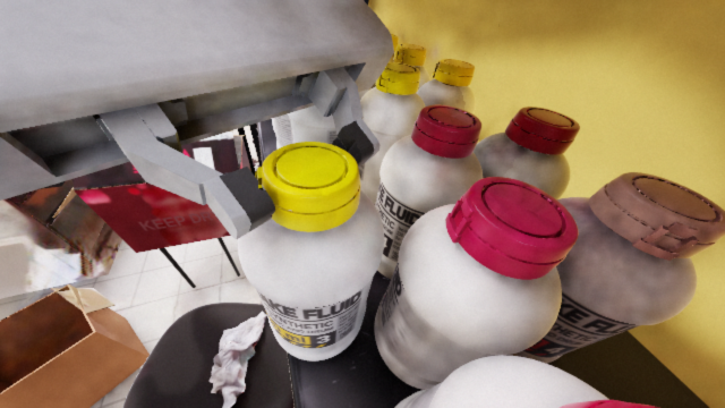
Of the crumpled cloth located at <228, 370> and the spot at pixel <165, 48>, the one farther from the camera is the crumpled cloth located at <228, 370>.
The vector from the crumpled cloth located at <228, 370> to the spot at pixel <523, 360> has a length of 826 millimeters.
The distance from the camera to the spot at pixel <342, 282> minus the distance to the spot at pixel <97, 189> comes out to -653 millimeters.
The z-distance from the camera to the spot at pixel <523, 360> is 82 millimeters.
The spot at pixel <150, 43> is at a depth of 70 millimeters.
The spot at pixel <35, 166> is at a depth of 64 millimeters.
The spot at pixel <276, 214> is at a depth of 91 millimeters.
